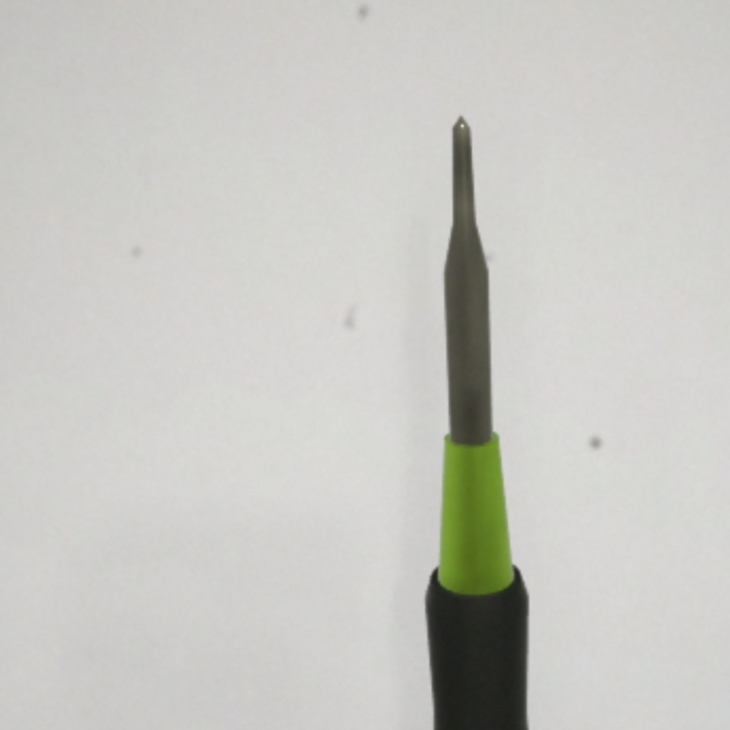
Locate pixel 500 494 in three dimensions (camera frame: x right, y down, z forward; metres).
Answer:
(0.011, 0.011, 0.090)

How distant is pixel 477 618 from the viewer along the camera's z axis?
9.0 cm

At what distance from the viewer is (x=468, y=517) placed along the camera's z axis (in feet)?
0.29

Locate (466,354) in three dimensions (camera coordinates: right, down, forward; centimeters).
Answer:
(0.8, -0.1, 8.6)

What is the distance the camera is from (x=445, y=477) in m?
0.09

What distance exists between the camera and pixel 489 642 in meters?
0.09

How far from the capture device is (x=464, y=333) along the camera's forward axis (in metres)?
0.09

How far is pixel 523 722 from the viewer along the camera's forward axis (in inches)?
3.77

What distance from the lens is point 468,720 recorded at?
93mm

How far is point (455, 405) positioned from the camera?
0.09m

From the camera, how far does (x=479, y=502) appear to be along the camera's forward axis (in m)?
0.09

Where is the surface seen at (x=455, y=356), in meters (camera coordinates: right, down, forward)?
(0.007, -0.001, 0.087)

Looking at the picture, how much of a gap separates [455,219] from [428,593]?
3.2 cm
